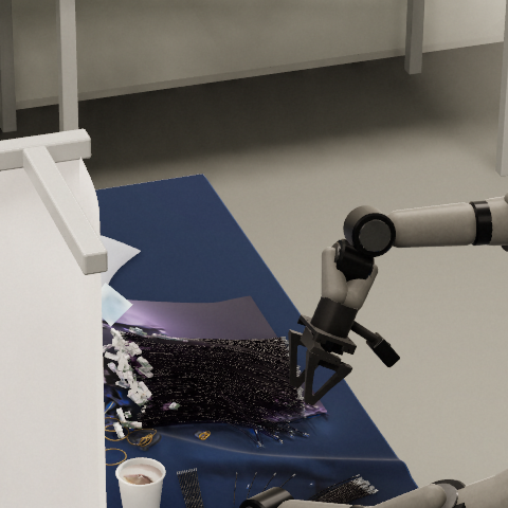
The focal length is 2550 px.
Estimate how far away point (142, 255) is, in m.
4.41
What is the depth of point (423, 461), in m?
5.20
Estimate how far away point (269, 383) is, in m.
4.01
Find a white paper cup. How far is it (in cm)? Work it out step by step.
Position in the image: (139, 488)
Opposite edges: (118, 482), (162, 482)
Span in pixels = 162 - 118 = 44 px
Actual span: about 6.4 cm
Depth = focal length * actual span / span in pixels = 2550 * 6.4 / 44 = 370.9 cm
